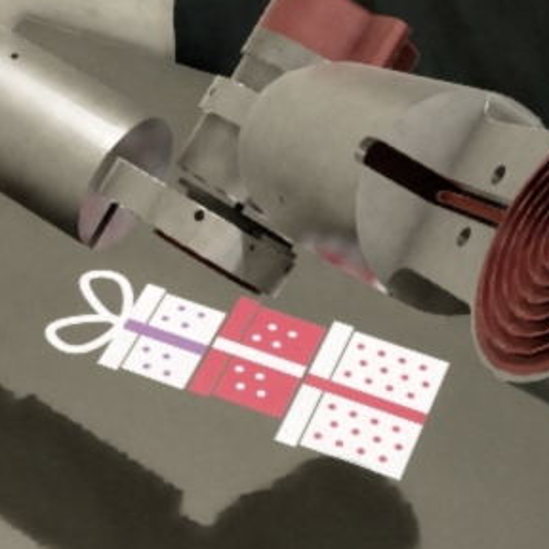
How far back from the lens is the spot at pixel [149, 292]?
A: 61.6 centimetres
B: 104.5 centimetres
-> B: 104.5 centimetres
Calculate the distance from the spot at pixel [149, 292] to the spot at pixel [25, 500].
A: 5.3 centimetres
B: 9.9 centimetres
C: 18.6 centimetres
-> C: 18.6 centimetres
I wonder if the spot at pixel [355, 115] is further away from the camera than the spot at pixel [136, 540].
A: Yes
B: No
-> B: No
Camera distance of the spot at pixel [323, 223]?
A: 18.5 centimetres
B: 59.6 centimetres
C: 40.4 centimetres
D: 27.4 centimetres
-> B: 59.6 centimetres
